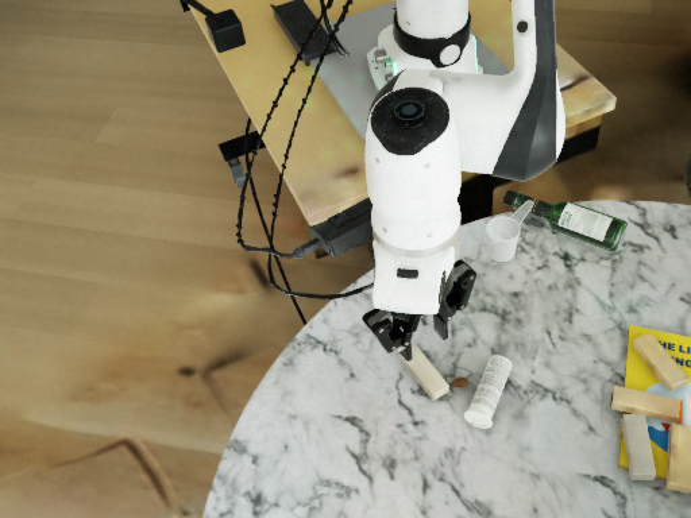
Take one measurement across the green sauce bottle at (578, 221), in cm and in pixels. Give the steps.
Physical size ≈ 16.4 cm
Endpoints: (513, 199), (624, 238)
Size in pixels = √((624 − 513)² + (238 − 199)²) = 118 px
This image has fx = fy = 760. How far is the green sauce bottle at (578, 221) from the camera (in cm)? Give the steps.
Distance = focal length × physical size / size in pixels = 760 × 16.4 / 118 = 105.6 cm
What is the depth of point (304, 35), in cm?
145.8
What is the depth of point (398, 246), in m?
0.729
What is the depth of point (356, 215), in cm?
82.5
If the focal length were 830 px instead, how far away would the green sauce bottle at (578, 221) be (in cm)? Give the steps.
Distance = focal length × physical size / size in pixels = 830 × 16.4 / 118 = 115.4 cm
